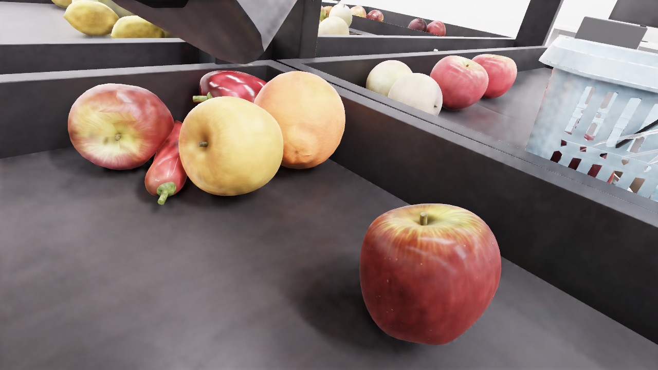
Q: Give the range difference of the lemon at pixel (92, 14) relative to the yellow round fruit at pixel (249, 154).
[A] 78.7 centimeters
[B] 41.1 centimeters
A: B
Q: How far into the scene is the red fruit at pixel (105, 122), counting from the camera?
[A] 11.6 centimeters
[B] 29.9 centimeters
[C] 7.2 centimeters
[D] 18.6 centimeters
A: B
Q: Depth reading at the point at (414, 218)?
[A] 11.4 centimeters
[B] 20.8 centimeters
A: B
